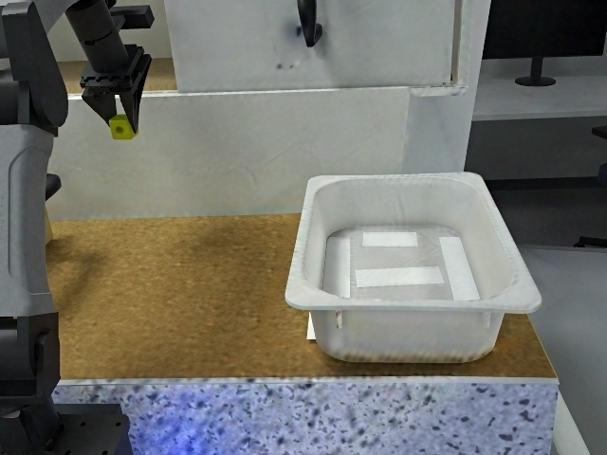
Looking through the camera, the yellow block seen at column 118, row 124 is about 92 cm away.
In this image, the depth of the white plastic bin seen at column 434, row 300 is roughly 67 cm.
The camera is separated from the surface at column 145, row 14 by 91 cm.
Comparing the surface at column 367, row 326 and the surface at column 599, row 340, the more distant object is the surface at column 599, row 340.
The camera is separated from the surface at column 147, row 227 by 113 cm.
Of the surface at column 174, row 41 and the surface at column 45, row 179, the more remote from the camera is the surface at column 174, row 41.
The distance between the lens and the surface at column 273, row 270 is 96 cm.
